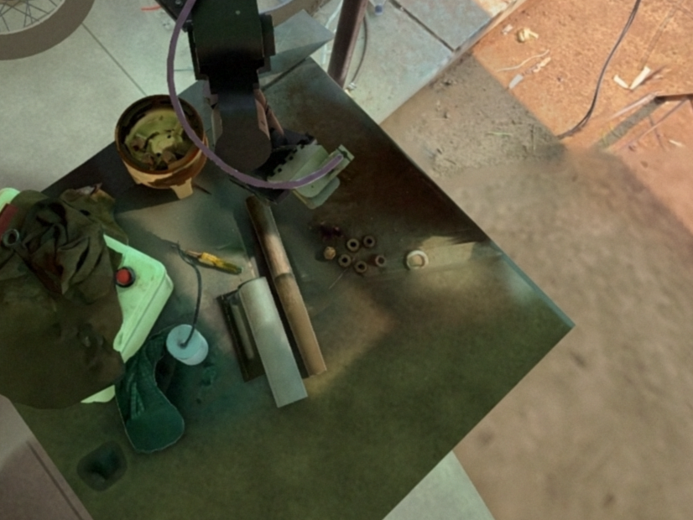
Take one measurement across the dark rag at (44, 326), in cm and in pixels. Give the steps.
Actual size ≈ 29.2 cm
Edge pixels: (43, 409), (47, 196)
Apparent size = sqrt((47 - 43)^2 + (409 - 196)^2) = 213 px
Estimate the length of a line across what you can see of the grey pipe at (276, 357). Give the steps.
Actual size ≈ 18.9 cm
Edge pixels: (249, 280), (292, 401)
Apparent size = sqrt((292 - 249)^2 + (401 - 280)^2) = 128 px
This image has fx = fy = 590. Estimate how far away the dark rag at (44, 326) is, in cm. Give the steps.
Distance = focal length * actual size / apparent size = 590 * 29.2 / 213 = 80.9 cm
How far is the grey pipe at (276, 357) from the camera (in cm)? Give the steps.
Distance = focal length * actual size / apparent size = 590 * 18.9 / 128 = 87.1 cm
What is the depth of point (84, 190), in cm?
99.3
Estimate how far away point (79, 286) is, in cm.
79.3
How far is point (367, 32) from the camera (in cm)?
209.4
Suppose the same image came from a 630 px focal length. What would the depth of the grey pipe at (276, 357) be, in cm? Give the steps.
Distance = focal length * actual size / apparent size = 630 * 18.9 / 128 = 93.0 cm
